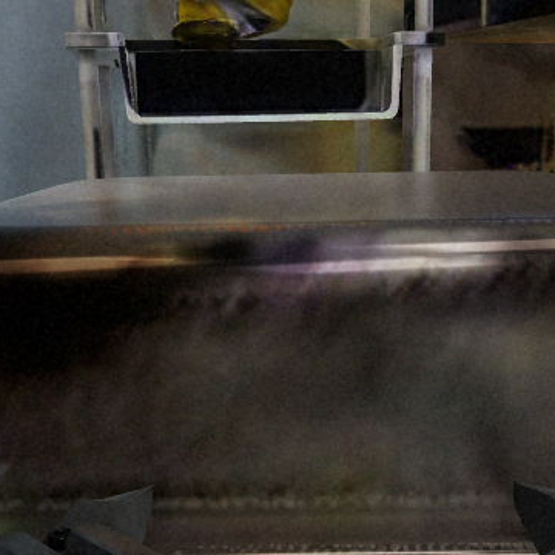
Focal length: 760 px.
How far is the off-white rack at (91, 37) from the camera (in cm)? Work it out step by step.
Physical size: about 29.7 cm
Edges: (80, 90), (431, 90)
Size in the image = 431 - 80 = 351 px
Distance = focal length * physical size / size in the image = 760 * 29.7 / 351 = 64.3 cm
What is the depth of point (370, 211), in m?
0.248
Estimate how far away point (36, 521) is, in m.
0.223
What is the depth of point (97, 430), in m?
0.218
